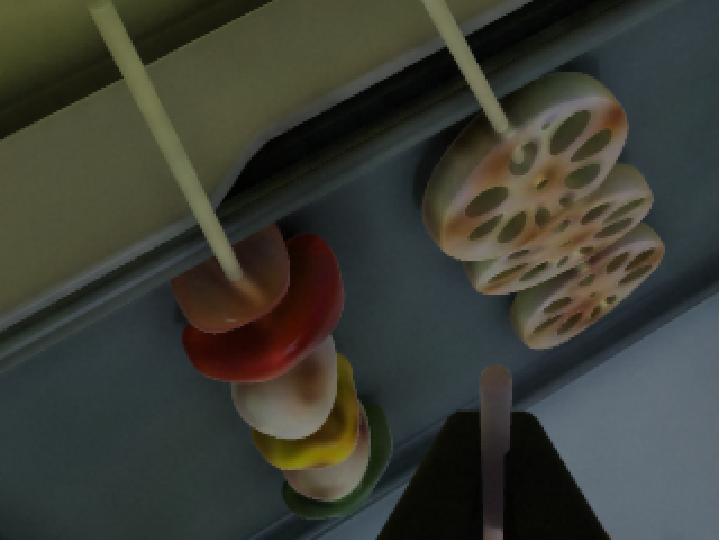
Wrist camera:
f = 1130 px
Using depth, how far is the mixed vegetable skewer seen at [261, 313] from point [48, 232], in cm?
Answer: 4.7
Point [48, 232] and point [23, 448]: how much farther off is the second one, in cm?
Answer: 3.8
which one closer to camera, the mixed vegetable skewer seen at [261, 313] or point [616, 185]?
Answer: mixed vegetable skewer seen at [261, 313]
How far off is point [104, 444] from whoever took this picture, in cm?
Answer: 29.9
camera to point [41, 50] distance pls
Use cm.
Answer: 27.8
